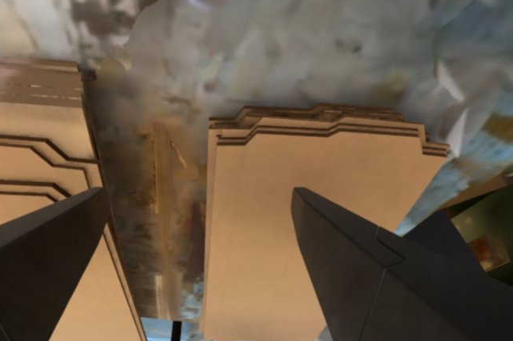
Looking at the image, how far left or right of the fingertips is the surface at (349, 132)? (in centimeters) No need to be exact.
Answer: About 7 centimeters right, I think.
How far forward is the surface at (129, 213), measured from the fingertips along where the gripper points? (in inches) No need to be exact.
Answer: Approx. 4 inches.
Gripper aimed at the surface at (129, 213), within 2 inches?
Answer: nope
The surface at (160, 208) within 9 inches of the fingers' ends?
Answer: yep
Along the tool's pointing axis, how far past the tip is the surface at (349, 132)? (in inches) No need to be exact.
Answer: 2 inches from the fingertips.
